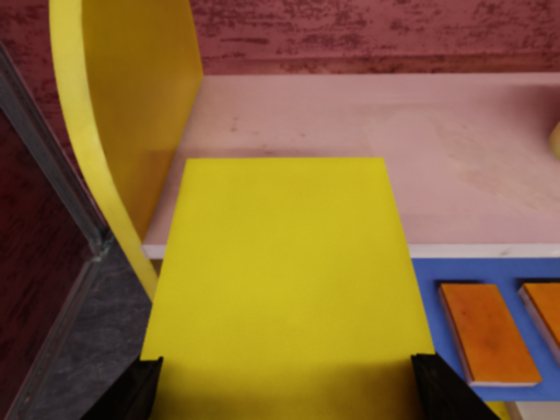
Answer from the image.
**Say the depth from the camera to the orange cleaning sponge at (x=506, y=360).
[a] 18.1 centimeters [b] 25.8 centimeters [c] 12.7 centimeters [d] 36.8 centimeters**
d

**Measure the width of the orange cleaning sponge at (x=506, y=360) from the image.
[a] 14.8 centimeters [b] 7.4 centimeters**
b

